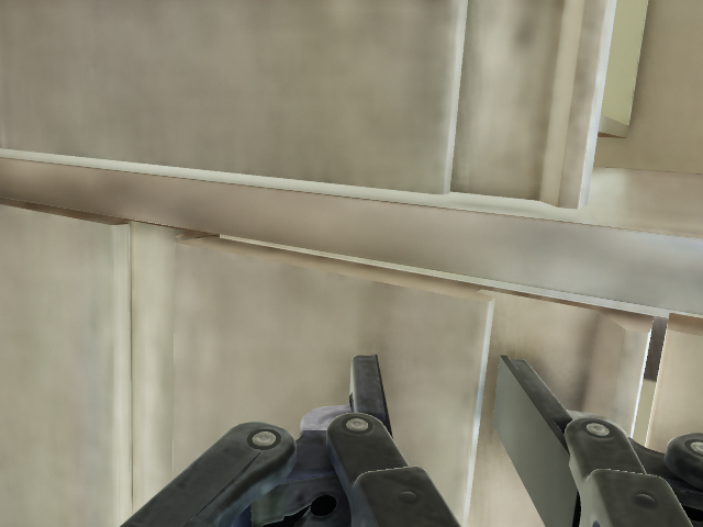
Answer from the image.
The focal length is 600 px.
**What's the camera's distance to point (x=638, y=344)? Tell me briefly.**
It's 5.5in away.

**what depth is point (x=632, y=479) at
Tell me briefly.**
Looks like 3.9in.

**Tell me the distance from the camera to point (x=449, y=516). Tell me briefly.**
Close to 3.4in.

**In this picture, how far from the camera is point (x=133, y=292)? Tell me briefly.**
I'd estimate 10.0in.

**Which one is more in the foreground, point (x=14, y=350) or point (x=211, y=524)? Tell me briefly.**
Should be point (x=211, y=524).

**What's the distance to point (x=591, y=239) from the camera position? Tell me briefly.**
That's 6.2in.

